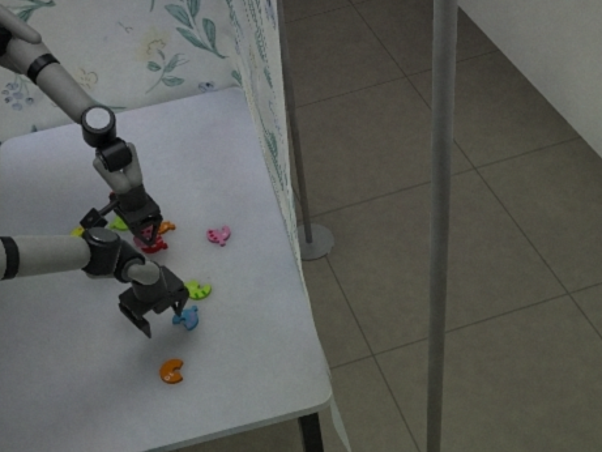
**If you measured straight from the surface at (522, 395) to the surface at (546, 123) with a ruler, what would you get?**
About 1.16 m.

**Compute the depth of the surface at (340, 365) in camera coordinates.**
The camera is 2.36 m from the surface at (340, 365).

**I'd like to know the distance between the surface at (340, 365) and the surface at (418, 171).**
roughly 0.84 m

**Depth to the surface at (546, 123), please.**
Its depth is about 3.01 m.

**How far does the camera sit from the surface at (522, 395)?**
Estimated at 2.23 m.

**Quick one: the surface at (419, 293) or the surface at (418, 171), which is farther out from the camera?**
The surface at (418, 171) is the more distant one.

